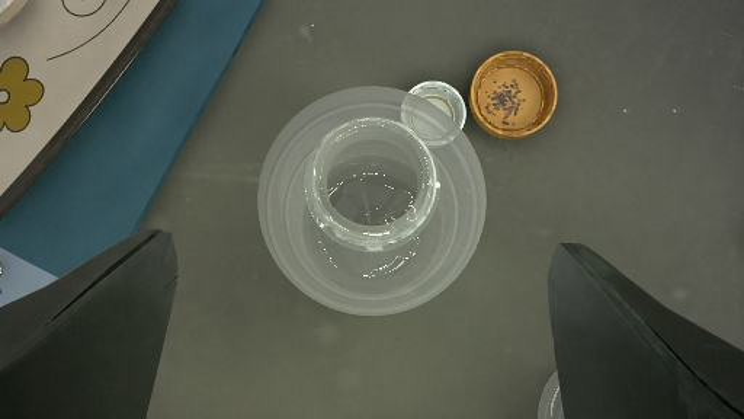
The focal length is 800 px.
Side to side, the width of the orange bottle cap at (x=499, y=90) is about 0.042 metres.
Going straight from the orange bottle cap at (x=499, y=90) to the clear bottle at (x=395, y=184) covers 0.067 metres.
The clear bottle at (x=395, y=184) measures 0.063 metres across.
